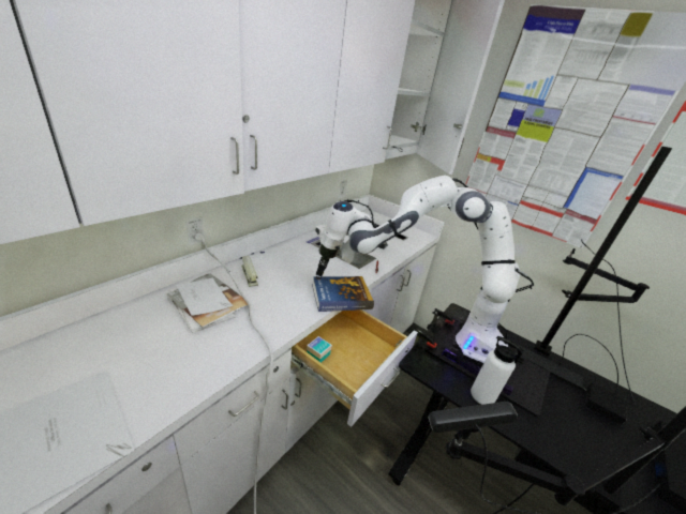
The range from the camera to the large envelope at (76, 450) is 0.78 meters.
In the comparison between the hardcover book at (357, 292) and the closed drawer at (235, 398), the closer to the camera is the closed drawer.
Measured from the camera, the cabinet door at (271, 56) is 0.97 meters away.
The depth of the point at (256, 104) is 0.99 meters.
The point at (524, 501) appears at a camera distance of 1.61 meters.
The distance between the lens and the point at (452, 25) is 1.65 meters.
The distance from the camera to the point at (416, 163) is 2.09 meters.
